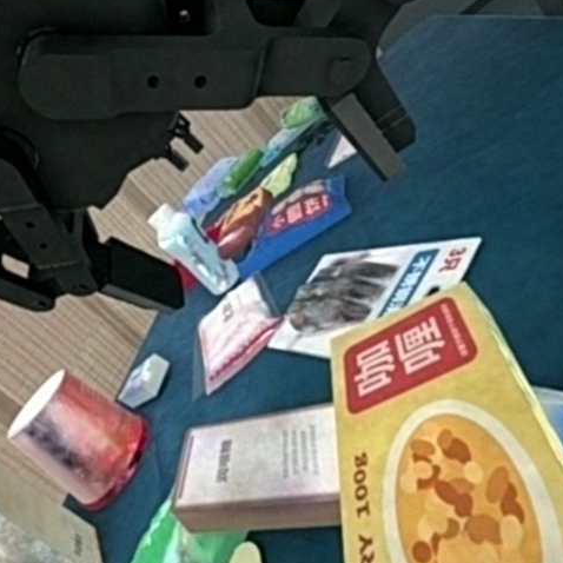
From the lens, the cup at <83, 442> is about fourteen inches away.
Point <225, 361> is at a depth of sixteen inches.
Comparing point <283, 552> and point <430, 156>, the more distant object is point <430, 156>.
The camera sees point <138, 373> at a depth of nineteen inches.
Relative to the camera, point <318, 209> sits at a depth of twenty-one inches.
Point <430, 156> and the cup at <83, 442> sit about twenty inches from each other.
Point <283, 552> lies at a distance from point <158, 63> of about eleven inches.
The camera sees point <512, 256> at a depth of twelve inches.
